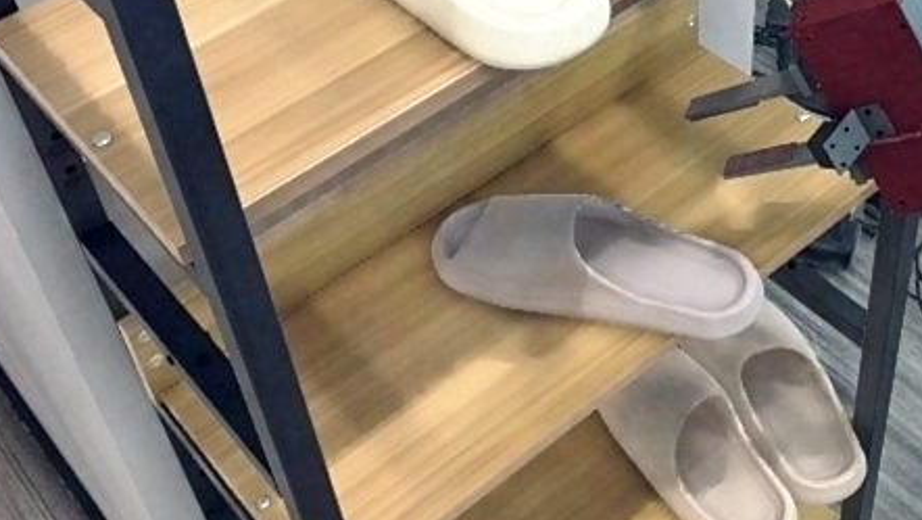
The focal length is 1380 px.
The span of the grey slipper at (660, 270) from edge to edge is 4 inches.
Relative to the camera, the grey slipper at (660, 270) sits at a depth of 43 inches.
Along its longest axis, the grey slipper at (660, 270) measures 11 inches.
